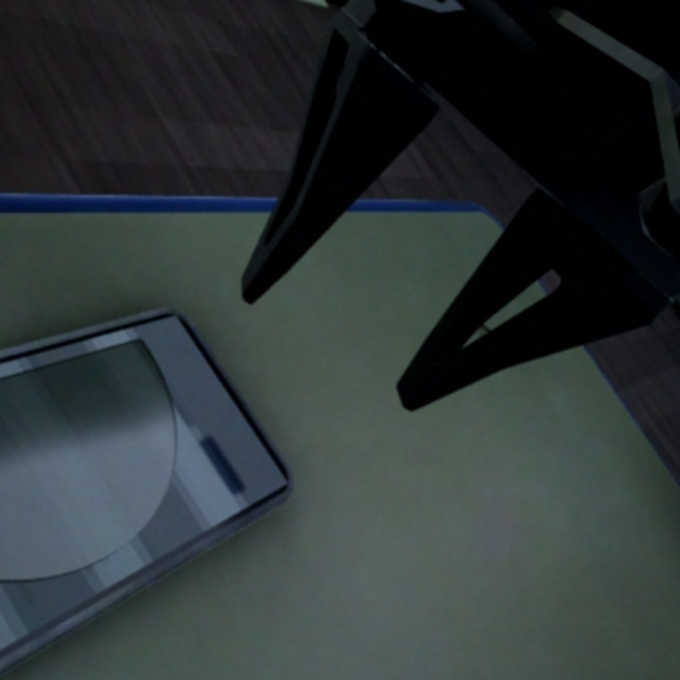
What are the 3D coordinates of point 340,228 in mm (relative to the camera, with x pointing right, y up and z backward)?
(0, 52, -398)

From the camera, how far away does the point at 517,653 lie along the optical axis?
12.10 inches

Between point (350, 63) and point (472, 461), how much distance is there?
0.21 meters

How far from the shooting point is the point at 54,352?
24.7 centimetres

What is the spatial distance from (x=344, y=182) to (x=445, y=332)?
7.4cm

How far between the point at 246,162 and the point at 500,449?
61.97 inches

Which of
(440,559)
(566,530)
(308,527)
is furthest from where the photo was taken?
(566,530)

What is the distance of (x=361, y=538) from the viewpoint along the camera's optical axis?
0.959ft

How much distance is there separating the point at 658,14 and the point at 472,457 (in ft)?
0.69

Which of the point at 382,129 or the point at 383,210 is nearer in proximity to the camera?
the point at 382,129

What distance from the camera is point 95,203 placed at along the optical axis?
0.31 metres

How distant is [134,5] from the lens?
1.95 meters

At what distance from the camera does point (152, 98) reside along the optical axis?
1.78m

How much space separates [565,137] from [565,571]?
0.713ft

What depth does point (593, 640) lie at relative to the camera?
13.34 inches

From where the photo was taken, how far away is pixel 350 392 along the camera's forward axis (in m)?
0.33

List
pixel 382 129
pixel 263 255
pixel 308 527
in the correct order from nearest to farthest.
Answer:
1. pixel 382 129
2. pixel 263 255
3. pixel 308 527

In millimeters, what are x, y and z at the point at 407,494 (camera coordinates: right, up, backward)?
(25, -58, -320)

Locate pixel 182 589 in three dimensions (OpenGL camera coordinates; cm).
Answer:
(-4.4, -6.9, -23.9)

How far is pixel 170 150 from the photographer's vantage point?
5.637 ft

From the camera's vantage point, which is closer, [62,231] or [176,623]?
[176,623]

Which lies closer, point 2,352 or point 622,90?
point 622,90

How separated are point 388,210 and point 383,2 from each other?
0.22 m
